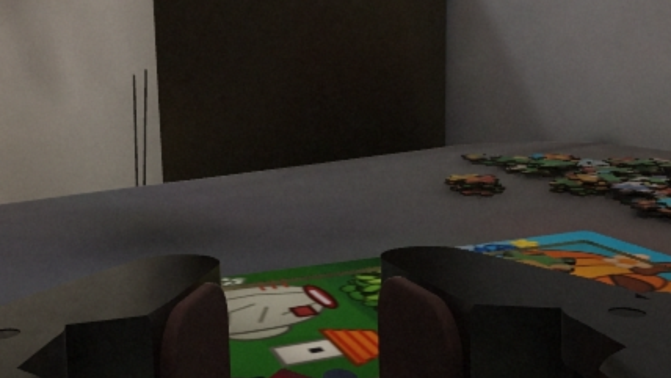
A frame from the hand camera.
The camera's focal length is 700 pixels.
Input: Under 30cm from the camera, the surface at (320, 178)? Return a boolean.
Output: false
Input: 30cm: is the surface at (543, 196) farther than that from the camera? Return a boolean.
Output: true
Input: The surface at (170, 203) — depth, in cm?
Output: Estimated at 46.5cm.
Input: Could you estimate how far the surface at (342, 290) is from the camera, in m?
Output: 0.287m or so.
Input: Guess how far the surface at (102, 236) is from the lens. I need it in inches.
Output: 15.1in from the camera.
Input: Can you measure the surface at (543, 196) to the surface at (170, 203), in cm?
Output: They're about 24.6cm apart.
